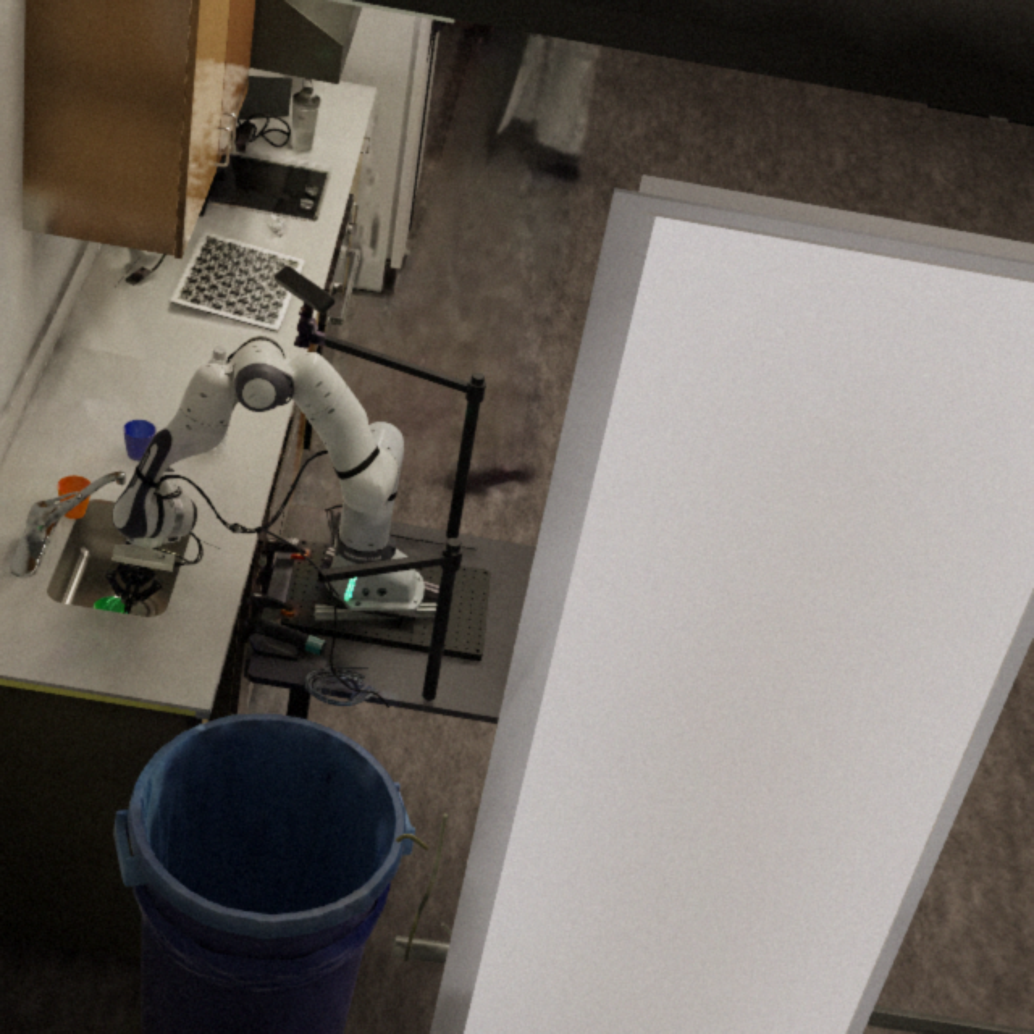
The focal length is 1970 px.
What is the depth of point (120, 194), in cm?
448.3
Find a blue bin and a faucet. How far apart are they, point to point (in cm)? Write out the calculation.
Blue bin: pixel (243, 892), depth ≈ 441.1 cm
Faucet: pixel (18, 566), depth ≈ 437.1 cm
Gap across the image ≈ 88.1 cm
Depth gap = 441.1 - 437.1 = 4.0 cm
Total distance = √(gap across the image² + depth gap²) = √(88.1² + 4.0²) = 88.2 cm
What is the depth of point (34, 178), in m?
4.471
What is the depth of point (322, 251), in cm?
566.5
